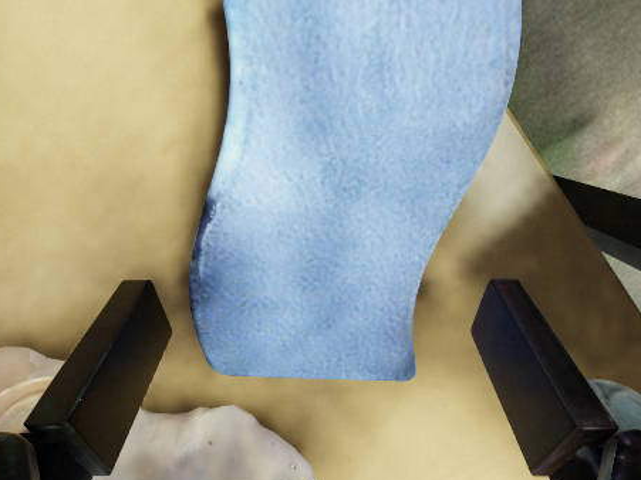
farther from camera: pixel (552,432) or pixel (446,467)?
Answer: pixel (446,467)
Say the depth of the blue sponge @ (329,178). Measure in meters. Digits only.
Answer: 0.080
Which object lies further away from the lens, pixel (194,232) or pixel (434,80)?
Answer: pixel (194,232)
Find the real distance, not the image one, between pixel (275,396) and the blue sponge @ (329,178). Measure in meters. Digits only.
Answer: 0.092
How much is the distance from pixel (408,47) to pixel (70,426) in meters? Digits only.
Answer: 0.095
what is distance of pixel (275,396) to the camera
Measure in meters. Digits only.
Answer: 0.131
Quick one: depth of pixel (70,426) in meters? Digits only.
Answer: 0.059
